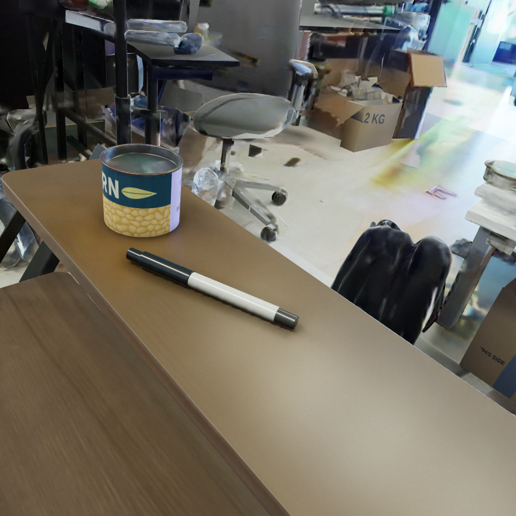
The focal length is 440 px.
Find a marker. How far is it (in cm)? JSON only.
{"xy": [211, 286], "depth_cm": 30.3}
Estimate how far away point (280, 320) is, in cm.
28.9
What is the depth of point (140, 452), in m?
0.344
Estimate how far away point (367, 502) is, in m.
0.202
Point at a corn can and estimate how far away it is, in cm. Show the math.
Pixel: (130, 187)
Edges: (102, 190), (180, 190)
Size in the image = 180 - 102 = 78 px
Real size: about 6.1 cm
Depth = focal length * real size / size in the image = 440 * 6.1 / 78 = 34.4 cm
